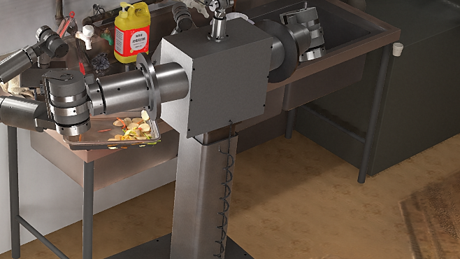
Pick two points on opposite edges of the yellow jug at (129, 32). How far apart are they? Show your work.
Actual size ≈ 14.4 cm
Endpoints: (114, 32), (149, 32)
Apparent size = 149 - 114 = 35 px
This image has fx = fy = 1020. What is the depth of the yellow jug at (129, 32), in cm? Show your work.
Distance from the camera = focal length * actual size / apparent size = 1020 * 14.4 / 35 = 419.7 cm
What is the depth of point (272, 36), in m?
3.44
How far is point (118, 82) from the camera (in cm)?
313.7
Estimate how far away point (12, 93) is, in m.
3.95
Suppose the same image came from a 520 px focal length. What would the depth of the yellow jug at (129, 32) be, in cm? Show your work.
Distance from the camera = focal length * actual size / apparent size = 520 * 14.4 / 35 = 213.9 cm
